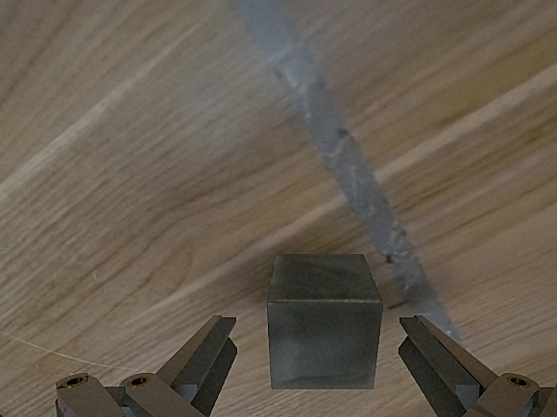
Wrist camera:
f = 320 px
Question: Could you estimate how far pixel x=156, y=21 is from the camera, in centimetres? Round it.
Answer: 17cm, roughly.

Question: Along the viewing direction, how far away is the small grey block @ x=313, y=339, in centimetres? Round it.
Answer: The small grey block @ x=313, y=339 sits about 15cm away.

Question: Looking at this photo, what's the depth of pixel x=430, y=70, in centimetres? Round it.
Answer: 16cm from the camera.

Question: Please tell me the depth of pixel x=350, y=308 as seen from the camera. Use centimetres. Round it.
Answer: Roughly 14cm.

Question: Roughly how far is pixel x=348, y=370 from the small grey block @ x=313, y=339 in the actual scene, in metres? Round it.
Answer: approx 0.03m

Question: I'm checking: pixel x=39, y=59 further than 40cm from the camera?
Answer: No.

